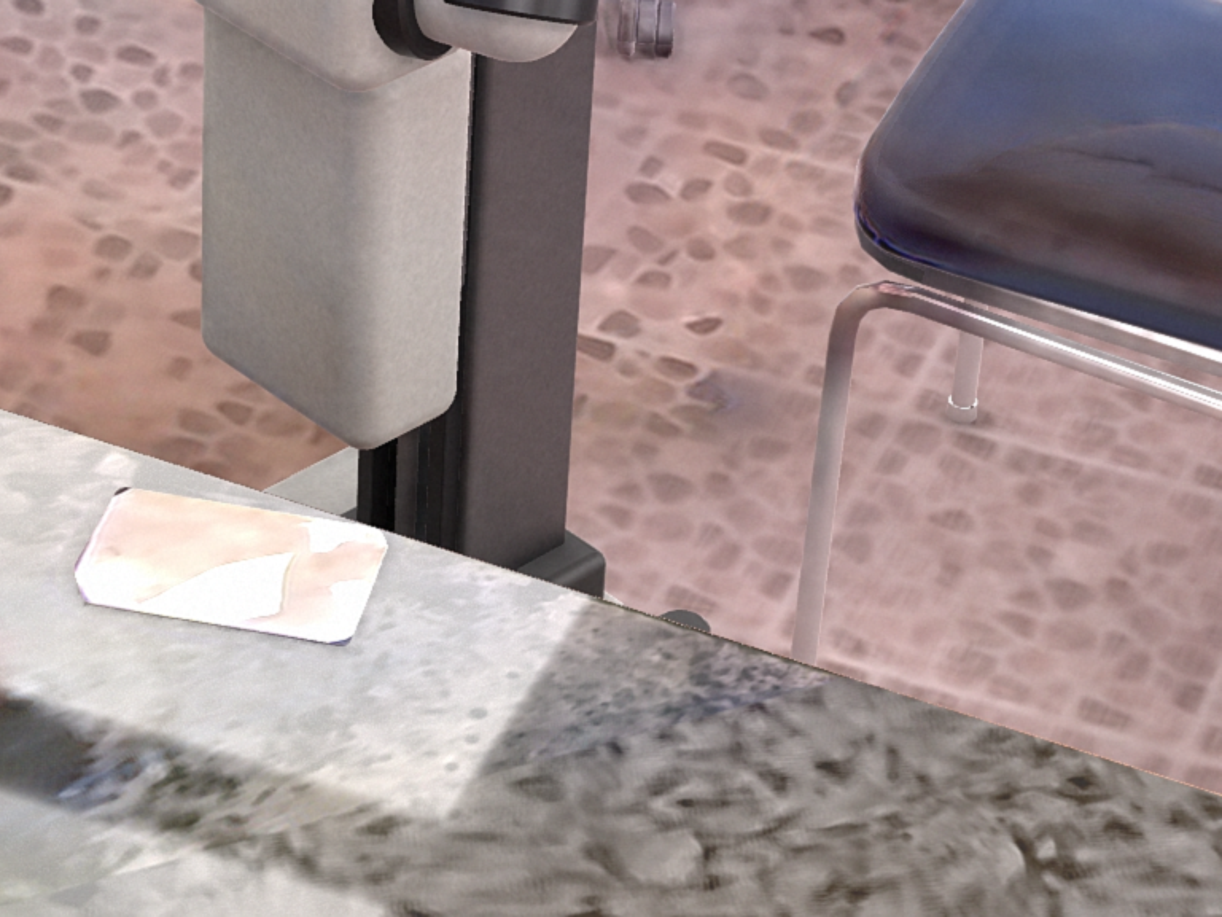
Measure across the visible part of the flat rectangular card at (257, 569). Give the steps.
Real size ~ 15.2 cm
Endpoints: (87, 542), (370, 588)
Size in the image = sqrt((370 - 87)**2 + (588 - 542)**2) = 287 px
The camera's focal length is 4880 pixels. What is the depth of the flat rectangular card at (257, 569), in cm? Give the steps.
Depth = focal length * real size / size in the image = 4880 * 15.2 / 287 = 258.5 cm
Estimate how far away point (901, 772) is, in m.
2.43
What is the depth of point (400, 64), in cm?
290.8
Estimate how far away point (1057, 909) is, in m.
2.35
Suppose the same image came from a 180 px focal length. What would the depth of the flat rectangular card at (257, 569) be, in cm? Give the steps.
Depth = focal length * real size / size in the image = 180 * 15.2 / 287 = 9.5 cm
